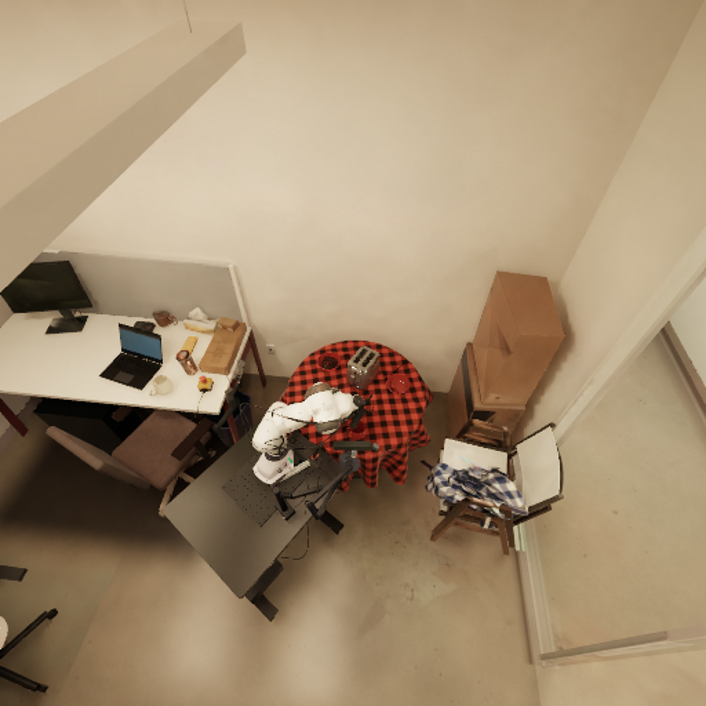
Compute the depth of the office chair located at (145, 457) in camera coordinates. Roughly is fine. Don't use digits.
Two hundred fifty-nine centimetres
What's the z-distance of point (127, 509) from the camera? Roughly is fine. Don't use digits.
Two hundred eighty-seven centimetres
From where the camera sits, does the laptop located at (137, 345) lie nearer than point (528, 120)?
No
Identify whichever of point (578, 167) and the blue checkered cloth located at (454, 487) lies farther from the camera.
The blue checkered cloth located at (454, 487)
